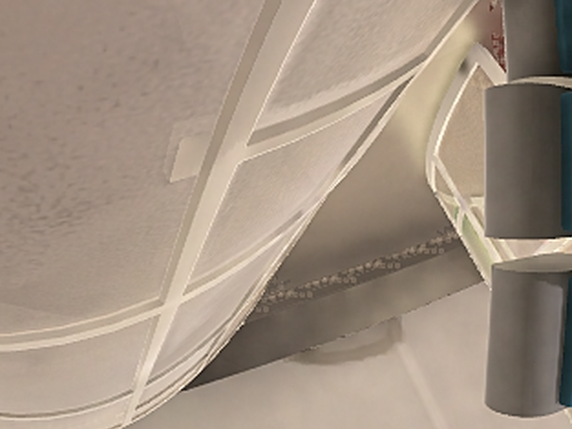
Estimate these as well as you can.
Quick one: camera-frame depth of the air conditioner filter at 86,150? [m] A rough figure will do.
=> That's 0.06m.
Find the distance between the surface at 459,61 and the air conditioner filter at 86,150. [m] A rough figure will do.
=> It comes to 0.23m.
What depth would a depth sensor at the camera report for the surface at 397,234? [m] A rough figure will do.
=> Roughly 0.44m from the viewpoint.
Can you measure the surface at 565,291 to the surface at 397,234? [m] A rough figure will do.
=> 0.37m
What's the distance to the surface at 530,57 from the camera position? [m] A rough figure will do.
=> 0.09m, roughly.
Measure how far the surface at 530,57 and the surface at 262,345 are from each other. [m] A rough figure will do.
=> The distance is about 0.42m.
